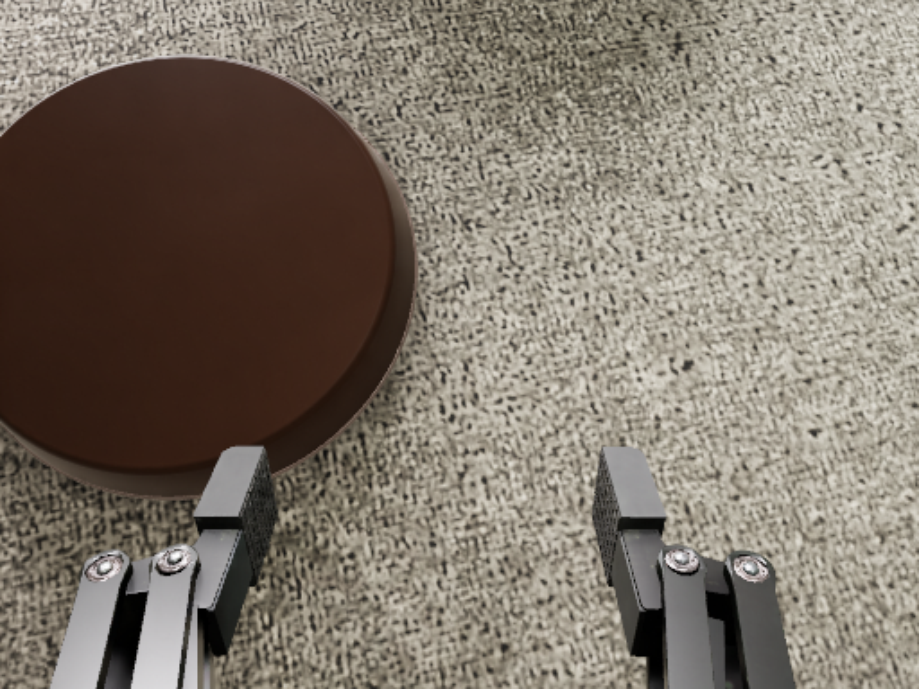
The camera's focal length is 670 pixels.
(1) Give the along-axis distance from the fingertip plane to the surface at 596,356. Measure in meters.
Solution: About 0.102 meters
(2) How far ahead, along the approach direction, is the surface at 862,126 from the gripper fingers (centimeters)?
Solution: About 17.2 centimeters
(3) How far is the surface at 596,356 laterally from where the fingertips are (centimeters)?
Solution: 5.3 centimeters right
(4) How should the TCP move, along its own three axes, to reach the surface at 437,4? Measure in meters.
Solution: 0.004 meters left; 0.066 meters up; 0.202 meters forward
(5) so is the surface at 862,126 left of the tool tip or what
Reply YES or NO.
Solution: NO
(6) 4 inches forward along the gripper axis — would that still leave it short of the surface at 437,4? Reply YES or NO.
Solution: YES
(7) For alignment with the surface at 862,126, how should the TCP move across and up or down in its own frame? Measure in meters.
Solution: 0.161 meters right; 0.026 meters up
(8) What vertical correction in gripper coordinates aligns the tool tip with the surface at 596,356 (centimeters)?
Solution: 3.5 centimeters down
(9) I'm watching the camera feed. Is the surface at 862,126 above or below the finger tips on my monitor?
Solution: Above
